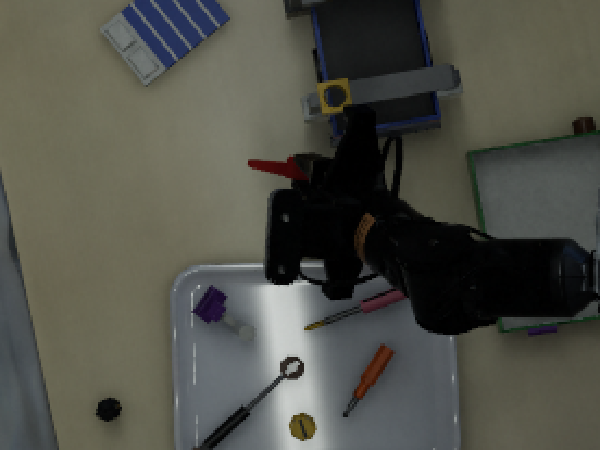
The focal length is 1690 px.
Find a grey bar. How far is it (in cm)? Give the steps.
Location: (370, 94)
Edges: (306, 102), (458, 72)
Size in pixels = sqrt((458 - 306)^2 + (102 - 72)^2) = 155 px
Physical size: about 13.5 cm
Distance = focal length * physical size / size in pixels = 1690 * 13.5 / 155 = 147.2 cm
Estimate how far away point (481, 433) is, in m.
1.550
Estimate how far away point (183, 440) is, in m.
1.568
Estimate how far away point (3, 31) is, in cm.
164.7
